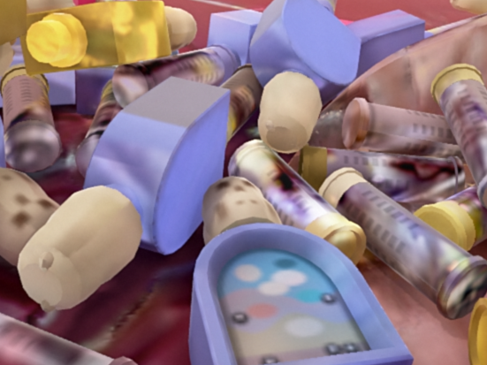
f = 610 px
Width of the yellow toy seen at (156, 27) greater than 10 mm? True or false?
Answer: true
